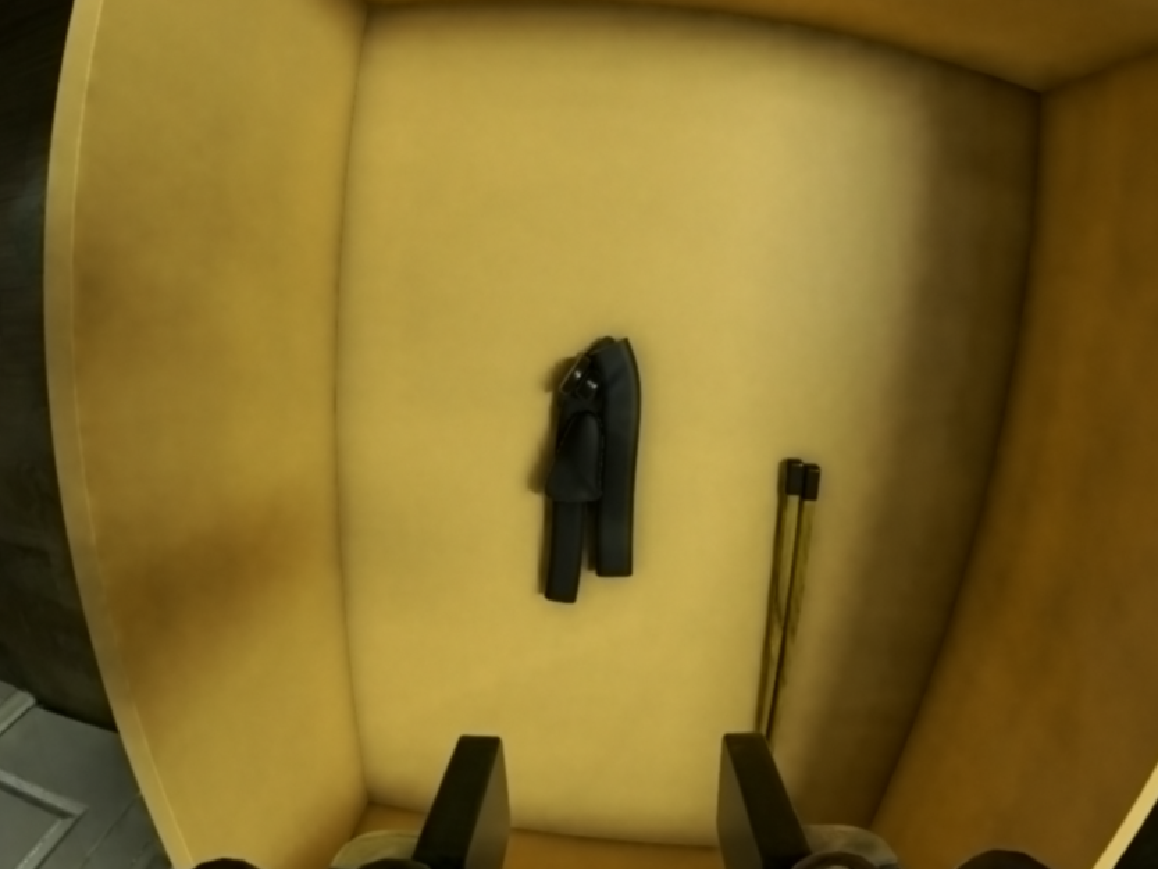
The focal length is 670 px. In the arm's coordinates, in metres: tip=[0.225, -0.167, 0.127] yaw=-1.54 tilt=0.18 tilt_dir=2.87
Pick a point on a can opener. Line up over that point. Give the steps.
Can opener: at (592, 469)
Spot straight below the gripper: (635, 458)
Offset right in the picture ~ -0.019 m
Offset up in the picture ~ -0.002 m
Picture right, in the arm's axes = (cos(yaw), sin(yaw)) = (cos(-1.54), sin(-1.54)) = (0.031, -1.000)
Picture up, in the arm's axes = (-sin(yaw), cos(yaw)) = (1.000, 0.031)
Move = offset right * picture right + offset up * picture up = -0.019 * (0.031, -1.000) + (-0.002) * (1.000, 0.031) = (-0.003, 0.019) m
New position = tip + move = (0.225, -0.167) + (-0.003, 0.019) = (0.222, -0.148) m
Length of the move = sqrt((-0.003)**2 + 0.019**2) = 0.019 m
Lined up before the move (within 0.02 m)? 0.019 < 0.02, so yes
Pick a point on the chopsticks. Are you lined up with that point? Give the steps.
Chopsticks: at (806, 495)
Spot straight below the gripper: (635, 458)
Offset right in the picture ~ 0.085 m
Offset up in the picture ~ -0.019 m
Picture right, in the arm's axes = (cos(yaw), sin(yaw)) = (cos(-1.54), sin(-1.54)) = (0.031, -1.000)
Picture up, in the arm's axes = (-sin(yaw), cos(yaw)) = (1.000, 0.031)
Move = offset right * picture right + offset up * picture up = 0.085 * (0.031, -1.000) + (-0.019) * (1.000, 0.031) = (-0.016, -0.086) m
New position = tip + move = (0.225, -0.167) + (-0.016, -0.086) = (0.209, -0.253) m
Length of the move = sqrt((-0.016)**2 + (-0.086)**2) = 0.087 m
Lined up (within 0.02 m)? 0.087 >= 0.02, so no
